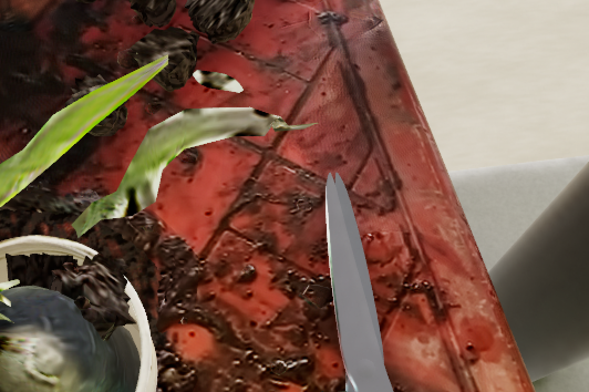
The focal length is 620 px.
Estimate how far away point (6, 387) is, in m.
0.19
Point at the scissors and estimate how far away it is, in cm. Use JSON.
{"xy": [342, 224], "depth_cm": 30.9}
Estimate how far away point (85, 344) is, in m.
0.21
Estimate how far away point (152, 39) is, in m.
0.35
